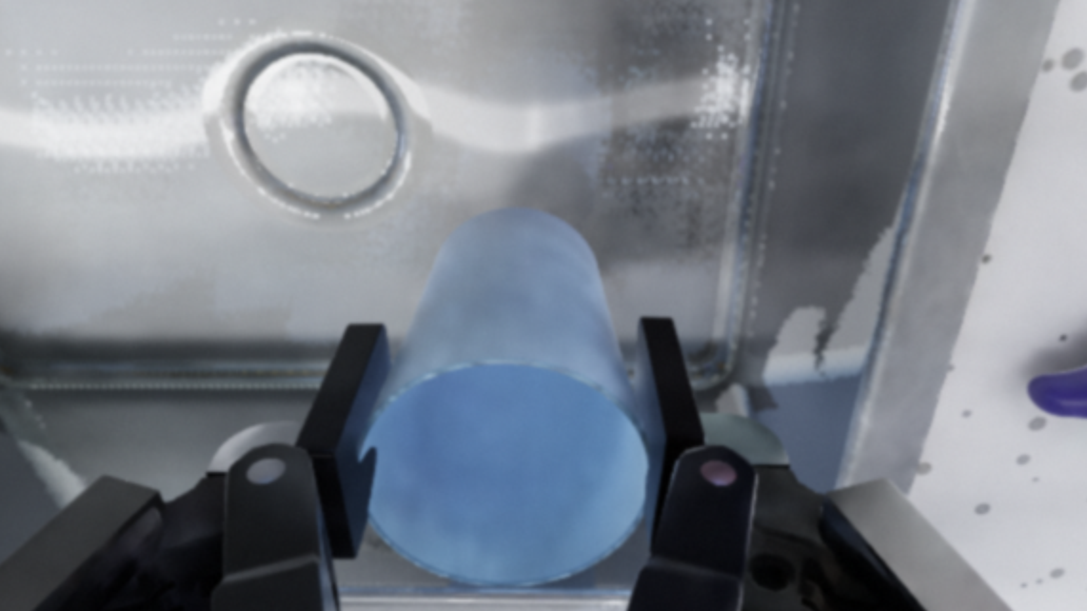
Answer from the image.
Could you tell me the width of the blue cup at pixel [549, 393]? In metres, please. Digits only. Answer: 0.044
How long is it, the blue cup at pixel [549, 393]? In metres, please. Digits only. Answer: 0.069
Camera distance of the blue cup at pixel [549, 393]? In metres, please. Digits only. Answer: 0.181
